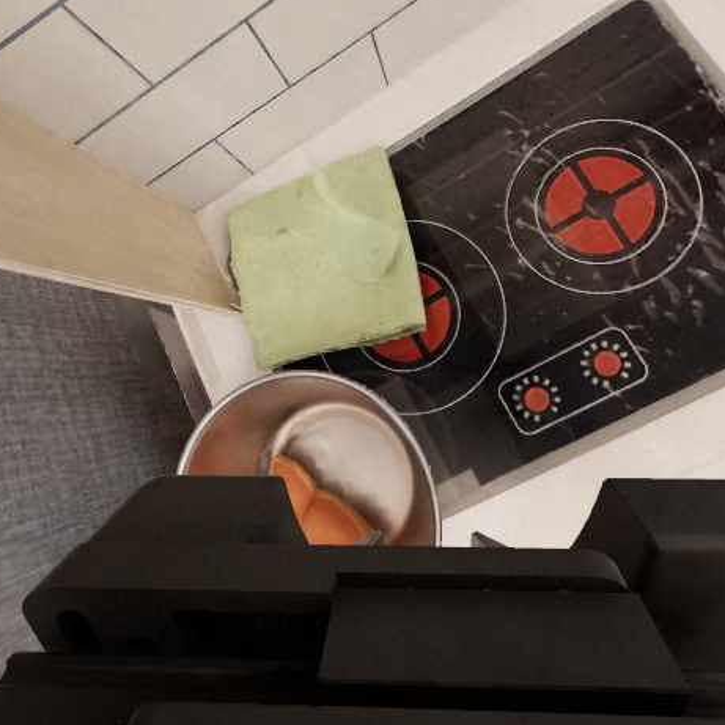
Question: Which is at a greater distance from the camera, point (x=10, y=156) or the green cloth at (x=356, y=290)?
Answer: the green cloth at (x=356, y=290)

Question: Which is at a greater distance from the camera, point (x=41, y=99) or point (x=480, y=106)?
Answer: point (x=480, y=106)

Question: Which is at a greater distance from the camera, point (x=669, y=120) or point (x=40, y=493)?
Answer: point (x=40, y=493)

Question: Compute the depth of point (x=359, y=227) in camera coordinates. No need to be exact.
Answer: about 8 inches

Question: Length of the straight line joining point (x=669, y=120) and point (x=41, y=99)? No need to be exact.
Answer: about 11 inches

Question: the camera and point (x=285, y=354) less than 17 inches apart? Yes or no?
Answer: yes

